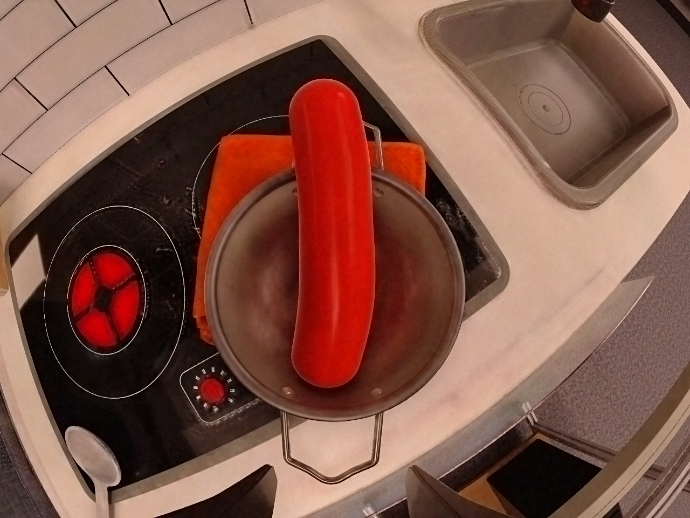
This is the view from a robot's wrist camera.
**Report fingertip-to-red toy sausage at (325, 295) range. Round it.**
6cm

**Quick sanity check: is the spoon closer than 31cm to the end effector tips? (Y/N)**
Y

**Where's the surface at (310, 362) relative to the claw, left or right?**
left

**Which way is the surface at (367, 143) from the gripper, left or right?**
right

**The surface at (501, 62) right of the gripper? (Y/N)**
Y

**please estimate depth for the surface at (367, 143)
Round it.**
17cm

**State the up/down offset of the surface at (367, 143) from the gripper's pointing line in the gripper's own frame. Round it.**
10cm up

